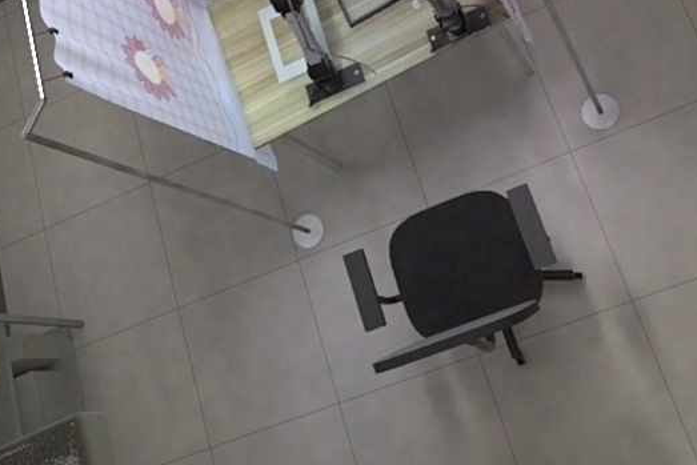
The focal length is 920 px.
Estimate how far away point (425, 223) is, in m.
3.20
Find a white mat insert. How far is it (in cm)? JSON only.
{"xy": [267, 12], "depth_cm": 334.4}
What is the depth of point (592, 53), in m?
3.62
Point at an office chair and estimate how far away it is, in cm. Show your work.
Pixel: (501, 249)
Edges: (359, 316), (558, 261)
Apparent size = √((558 − 359)² + (316 − 261)²) = 206 px
Physical size ≈ 65.4 cm
Distance = focal length × physical size / apparent size = 920 × 65.4 / 206 = 292.1 cm
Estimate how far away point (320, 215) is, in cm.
388.5
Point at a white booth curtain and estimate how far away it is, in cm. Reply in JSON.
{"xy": [152, 36], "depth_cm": 295.1}
